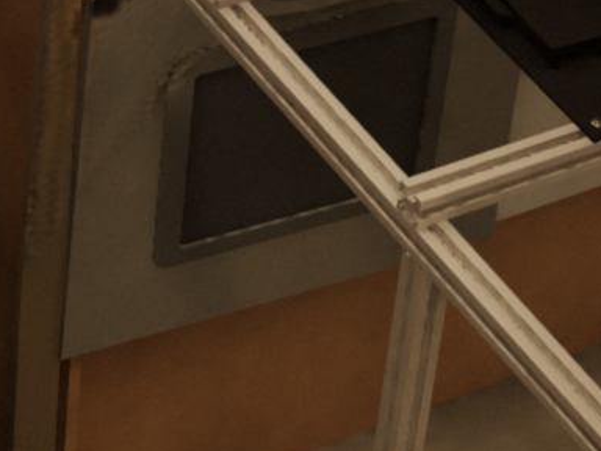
1. Quick sanity check: the surface at (53, 298) more than 1 meter out from the camera?
Yes
2. Less than 5 meters from the camera: is that where the surface at (96, 382) is?
Yes
3. What's the range from the camera to the surface at (589, 24), in metres?
1.86 meters
4. What distance separates the surface at (376, 379) from the camera, in metres?
2.62 meters
5. how far away is the surface at (443, 392) from the camera in this shot
Measure in metres.
2.68 meters
